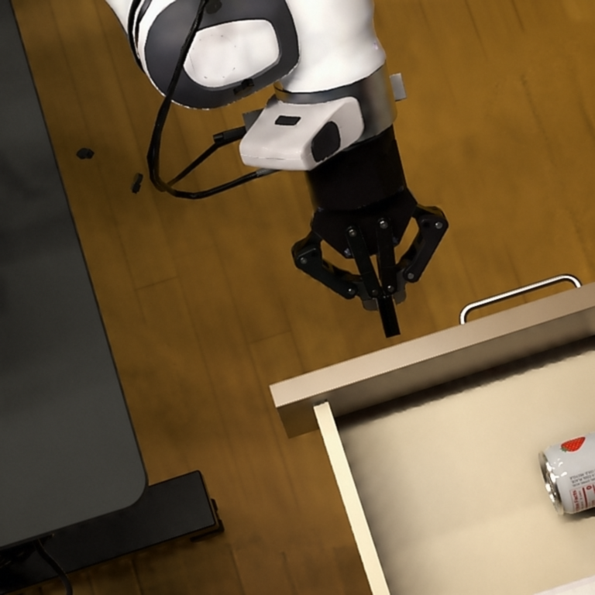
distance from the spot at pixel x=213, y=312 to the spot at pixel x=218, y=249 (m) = 0.08
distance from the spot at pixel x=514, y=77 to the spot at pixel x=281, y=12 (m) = 1.06
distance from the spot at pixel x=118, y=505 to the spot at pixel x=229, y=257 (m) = 0.92
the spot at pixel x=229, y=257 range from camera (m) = 2.29
